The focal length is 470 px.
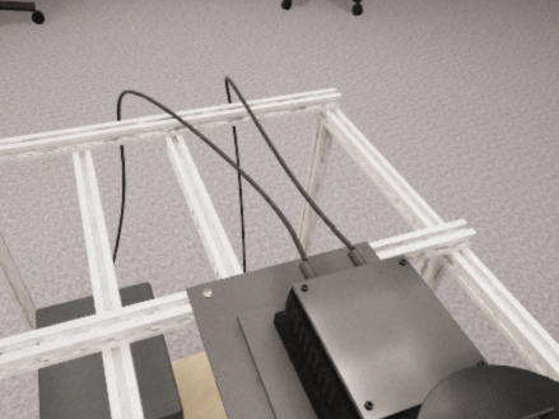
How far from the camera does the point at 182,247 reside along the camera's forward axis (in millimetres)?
1191

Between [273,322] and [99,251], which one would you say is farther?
[99,251]

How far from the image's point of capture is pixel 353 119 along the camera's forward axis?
1711mm

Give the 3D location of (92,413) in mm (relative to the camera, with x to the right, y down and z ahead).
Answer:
(-219, 238, 532)

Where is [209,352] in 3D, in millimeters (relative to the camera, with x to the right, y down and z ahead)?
(-49, 99, 321)

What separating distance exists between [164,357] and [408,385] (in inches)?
16.04

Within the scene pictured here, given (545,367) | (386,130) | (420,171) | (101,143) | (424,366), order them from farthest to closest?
(386,130) > (420,171) > (101,143) > (545,367) > (424,366)

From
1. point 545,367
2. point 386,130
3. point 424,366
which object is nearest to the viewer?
point 424,366

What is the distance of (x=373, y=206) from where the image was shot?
1371 millimetres

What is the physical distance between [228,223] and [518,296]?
2.432 feet

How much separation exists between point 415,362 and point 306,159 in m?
1.262

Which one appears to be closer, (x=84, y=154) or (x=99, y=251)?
(x=99, y=251)

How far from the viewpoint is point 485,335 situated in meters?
1.086

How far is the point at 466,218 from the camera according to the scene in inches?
53.90

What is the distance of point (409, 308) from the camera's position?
29.9 centimetres

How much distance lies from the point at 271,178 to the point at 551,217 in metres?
0.811

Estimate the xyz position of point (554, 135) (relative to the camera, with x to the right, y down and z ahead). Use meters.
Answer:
(0.968, -0.262, 1.732)

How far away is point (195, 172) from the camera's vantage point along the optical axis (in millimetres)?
498

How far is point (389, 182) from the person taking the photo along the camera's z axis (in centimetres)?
51.3

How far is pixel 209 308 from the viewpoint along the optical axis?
0.347 metres

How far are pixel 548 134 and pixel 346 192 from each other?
84.8 cm

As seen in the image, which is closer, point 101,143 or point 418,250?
point 418,250

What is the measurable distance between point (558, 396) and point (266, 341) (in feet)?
0.553
